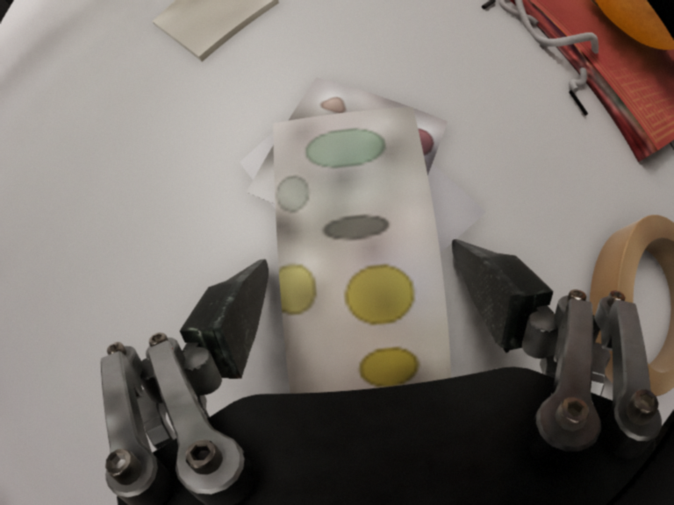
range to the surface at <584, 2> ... 6 in
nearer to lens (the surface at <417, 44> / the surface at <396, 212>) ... The surface at <396, 212>
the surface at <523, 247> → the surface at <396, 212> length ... 3 in
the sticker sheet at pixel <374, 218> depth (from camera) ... 5 in
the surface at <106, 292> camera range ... 6 in
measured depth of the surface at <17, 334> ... 6 in
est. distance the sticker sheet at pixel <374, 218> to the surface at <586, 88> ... 8 in
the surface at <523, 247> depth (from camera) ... 5 in
